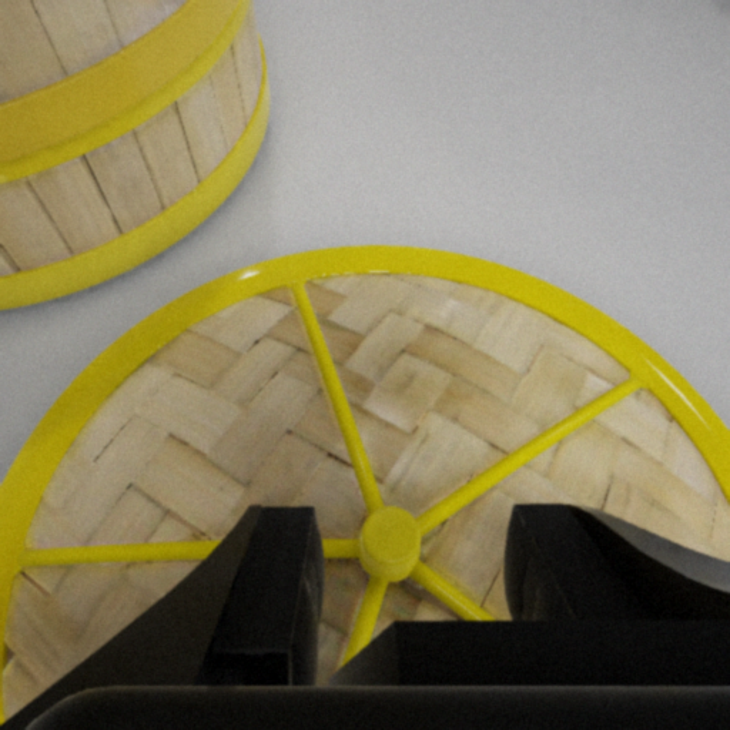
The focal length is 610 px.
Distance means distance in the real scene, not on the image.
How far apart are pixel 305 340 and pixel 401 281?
4.1 centimetres

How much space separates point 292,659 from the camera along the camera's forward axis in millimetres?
74

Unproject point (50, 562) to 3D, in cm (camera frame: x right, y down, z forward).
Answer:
(-7.7, 4.9, 15.0)

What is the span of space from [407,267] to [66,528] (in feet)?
0.410

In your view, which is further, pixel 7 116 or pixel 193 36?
pixel 193 36

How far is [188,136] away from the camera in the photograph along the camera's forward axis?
20.7 cm

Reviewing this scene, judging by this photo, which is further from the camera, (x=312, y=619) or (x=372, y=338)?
(x=372, y=338)

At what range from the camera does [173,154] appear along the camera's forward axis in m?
0.206

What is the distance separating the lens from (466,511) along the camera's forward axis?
5.62 inches

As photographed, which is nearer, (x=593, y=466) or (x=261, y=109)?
(x=593, y=466)

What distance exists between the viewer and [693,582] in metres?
0.065

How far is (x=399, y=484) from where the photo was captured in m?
0.146

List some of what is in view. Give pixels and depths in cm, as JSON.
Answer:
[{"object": "bamboo steamer basket", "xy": [94, 237], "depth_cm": 20.6}]

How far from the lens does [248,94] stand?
0.236 metres

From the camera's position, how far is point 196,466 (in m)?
0.154

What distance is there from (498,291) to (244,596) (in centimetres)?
14.0

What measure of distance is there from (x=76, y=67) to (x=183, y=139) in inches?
1.83

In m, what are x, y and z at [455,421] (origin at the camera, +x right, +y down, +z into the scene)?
(0.023, 0.015, 0.158)
